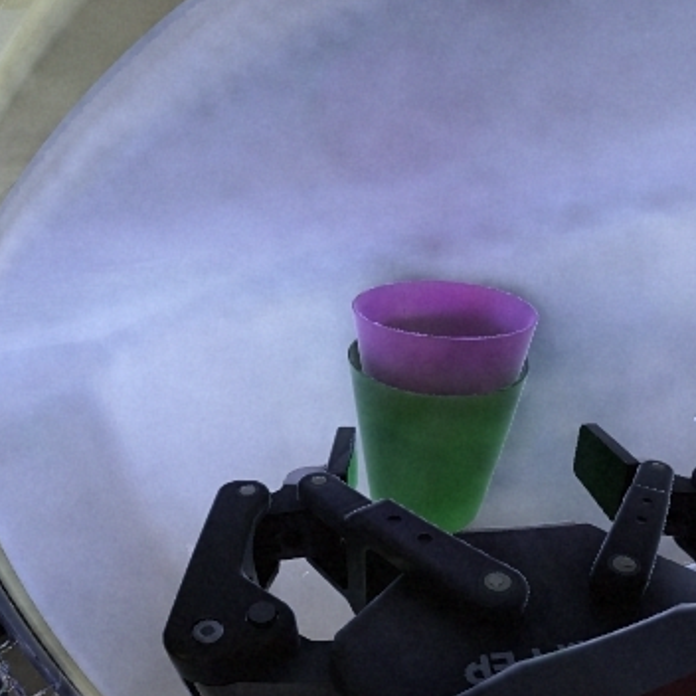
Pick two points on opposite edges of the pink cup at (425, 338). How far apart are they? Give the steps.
Real size ≈ 6.6 cm
Edges: (356, 338), (531, 338)
Apparent size = 531 − 356 = 175 px
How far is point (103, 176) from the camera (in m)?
0.080
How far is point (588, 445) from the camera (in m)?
0.146
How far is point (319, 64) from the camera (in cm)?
6.4
